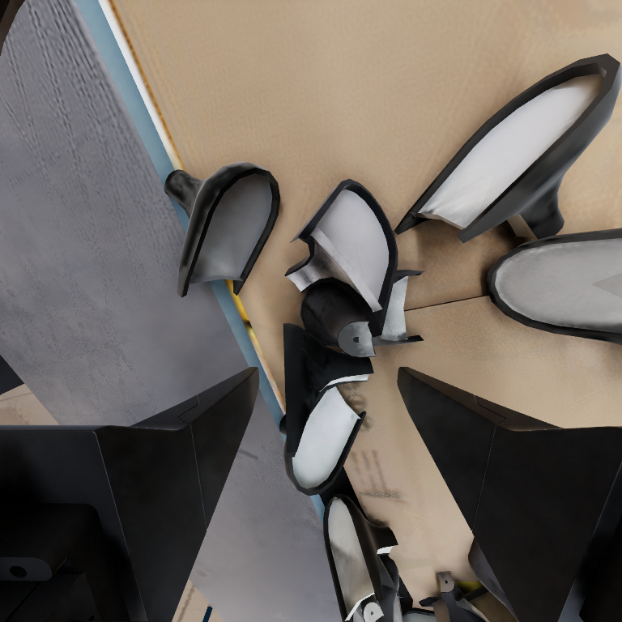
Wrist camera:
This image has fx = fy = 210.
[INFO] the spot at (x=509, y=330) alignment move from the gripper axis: Right by 100 mm, then up by 20 mm.
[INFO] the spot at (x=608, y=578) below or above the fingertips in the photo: Below.
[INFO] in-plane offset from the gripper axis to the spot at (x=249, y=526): Left by 66 mm, then down by 180 mm.
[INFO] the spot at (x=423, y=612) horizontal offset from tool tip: Right by 107 mm.
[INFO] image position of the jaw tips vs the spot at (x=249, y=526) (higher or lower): Higher.
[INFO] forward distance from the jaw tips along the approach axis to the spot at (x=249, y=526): 48 mm.
